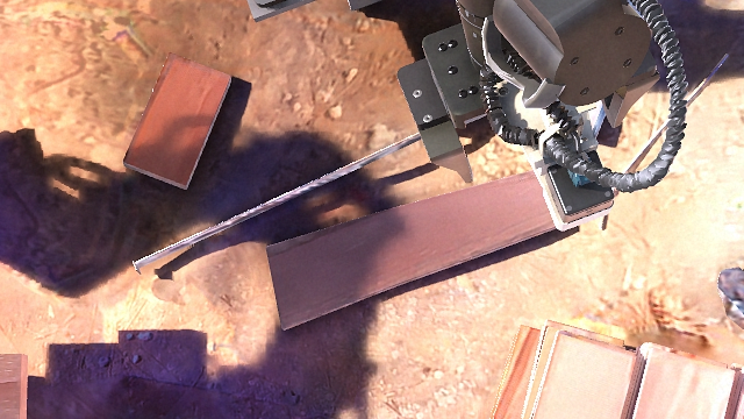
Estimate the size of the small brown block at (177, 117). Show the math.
Physical size ≈ 11.6 cm
Opposite edges: (153, 177), (200, 64)
Size in the image = sqrt((200 - 153)^2 + (177 - 64)^2) = 122 px
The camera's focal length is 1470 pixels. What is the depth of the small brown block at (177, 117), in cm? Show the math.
Depth = focal length * physical size / size in the image = 1470 * 11.6 / 122 = 139.8 cm
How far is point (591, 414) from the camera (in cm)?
114.2
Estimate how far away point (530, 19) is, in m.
0.723
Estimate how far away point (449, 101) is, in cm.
83.4
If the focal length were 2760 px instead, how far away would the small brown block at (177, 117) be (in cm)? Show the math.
Depth = focal length * physical size / size in the image = 2760 * 11.6 / 122 = 262.4 cm
